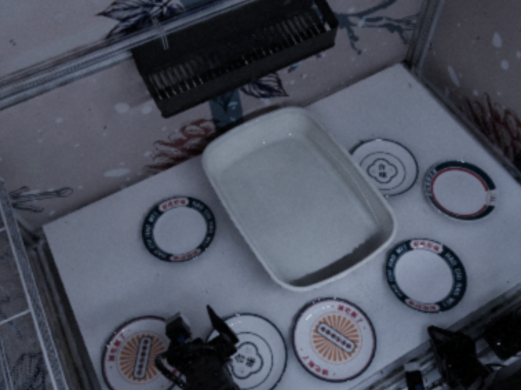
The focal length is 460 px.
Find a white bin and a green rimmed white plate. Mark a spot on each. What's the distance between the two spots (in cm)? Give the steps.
White bin: pixel (305, 221), depth ≈ 112.5 cm
Green rimmed white plate: pixel (430, 288), depth ≈ 103.4 cm
Gap across the image ≈ 31.3 cm
Depth gap = 112.5 - 103.4 = 9.1 cm
Distance = sqrt(gap across the image^2 + depth gap^2) = sqrt(31.3^2 + 9.1^2) = 32.6 cm
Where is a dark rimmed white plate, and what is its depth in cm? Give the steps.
Position in the image: (465, 196)
Edge pixels: (424, 190), (498, 190)
Size in the image = 498 - 424 = 74 px
Actual size ≈ 18.2 cm
Depth = focal length * actual size / size in the image = 460 * 18.2 / 74 = 113.1 cm
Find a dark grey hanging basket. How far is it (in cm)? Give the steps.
Position in the image: (243, 25)
Edge pixels: (146, 86), (330, 7)
Size in the image = sqrt((330 - 146)^2 + (86 - 7)^2) = 200 px
Actual size ≈ 40.7 cm
Depth = focal length * actual size / size in the image = 460 * 40.7 / 200 = 93.6 cm
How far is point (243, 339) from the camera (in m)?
0.99
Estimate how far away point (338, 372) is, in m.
0.95
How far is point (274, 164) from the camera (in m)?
1.21
